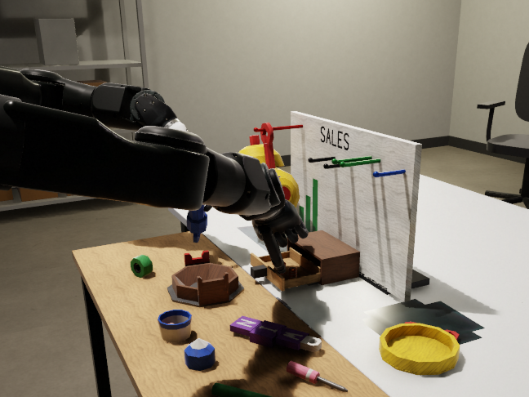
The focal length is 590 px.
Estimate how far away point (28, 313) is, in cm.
260.3
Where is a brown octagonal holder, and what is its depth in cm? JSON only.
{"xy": [218, 279], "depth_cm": 95.1}
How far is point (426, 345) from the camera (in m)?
0.833
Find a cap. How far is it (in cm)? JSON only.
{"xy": [201, 350], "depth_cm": 78.0}
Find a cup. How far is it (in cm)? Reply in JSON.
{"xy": [166, 329], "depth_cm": 84.5}
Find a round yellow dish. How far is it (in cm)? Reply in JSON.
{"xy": [410, 345], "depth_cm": 83.1}
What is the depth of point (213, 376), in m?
0.770
